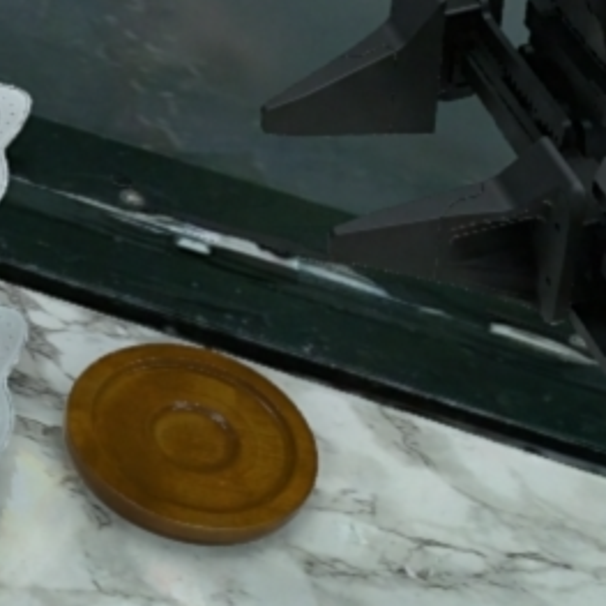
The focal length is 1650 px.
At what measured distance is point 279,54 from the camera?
98.7cm

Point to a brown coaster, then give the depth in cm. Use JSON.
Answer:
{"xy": [210, 457], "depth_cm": 69.8}

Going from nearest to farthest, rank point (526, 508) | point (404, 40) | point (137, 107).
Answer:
point (404, 40)
point (526, 508)
point (137, 107)

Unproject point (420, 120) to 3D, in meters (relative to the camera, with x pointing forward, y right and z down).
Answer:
(0.601, 0.043, -0.066)

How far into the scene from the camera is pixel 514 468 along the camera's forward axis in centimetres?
76.4

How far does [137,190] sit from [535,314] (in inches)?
8.49

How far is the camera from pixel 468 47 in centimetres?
58.7

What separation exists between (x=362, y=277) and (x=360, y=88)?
0.270 meters

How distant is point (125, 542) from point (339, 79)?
21.2 cm

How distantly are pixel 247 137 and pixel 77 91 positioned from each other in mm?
97

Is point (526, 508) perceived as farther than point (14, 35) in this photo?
No

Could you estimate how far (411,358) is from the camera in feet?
2.621

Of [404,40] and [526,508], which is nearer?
[404,40]

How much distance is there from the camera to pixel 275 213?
85.8 cm

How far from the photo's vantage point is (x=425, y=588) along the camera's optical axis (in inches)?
27.11

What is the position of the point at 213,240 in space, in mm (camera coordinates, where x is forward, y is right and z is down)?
(823, -45, -31)

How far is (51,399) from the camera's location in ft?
2.316

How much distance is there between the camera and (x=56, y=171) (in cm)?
82.8
